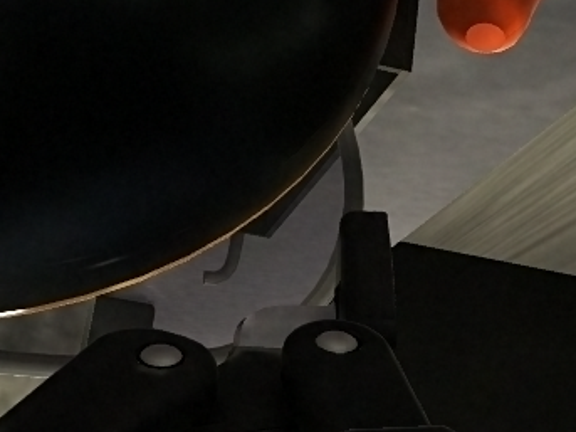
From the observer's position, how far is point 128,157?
20.0 cm

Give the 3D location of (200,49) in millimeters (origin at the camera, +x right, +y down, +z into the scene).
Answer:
(-16, -31, 212)

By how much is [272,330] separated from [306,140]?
0.309 feet

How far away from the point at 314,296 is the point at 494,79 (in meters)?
0.463

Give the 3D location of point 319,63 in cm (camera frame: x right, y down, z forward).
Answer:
(0.6, -3.1, 22.7)

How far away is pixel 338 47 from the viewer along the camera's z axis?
23.2 cm

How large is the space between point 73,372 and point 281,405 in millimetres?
22

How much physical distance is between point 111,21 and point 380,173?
0.638m

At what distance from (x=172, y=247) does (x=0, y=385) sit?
2.159ft

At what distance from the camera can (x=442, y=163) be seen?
2.627 ft

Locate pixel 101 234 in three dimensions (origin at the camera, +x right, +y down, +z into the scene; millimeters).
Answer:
(-32, 3, 198)

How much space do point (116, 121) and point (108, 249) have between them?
23 mm

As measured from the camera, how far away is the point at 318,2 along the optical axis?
9.04 inches

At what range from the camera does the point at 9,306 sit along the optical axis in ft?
0.640

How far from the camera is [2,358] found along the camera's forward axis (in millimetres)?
203

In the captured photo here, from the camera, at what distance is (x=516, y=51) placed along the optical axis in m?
0.626

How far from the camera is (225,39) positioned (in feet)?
0.706

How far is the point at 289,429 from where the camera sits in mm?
118
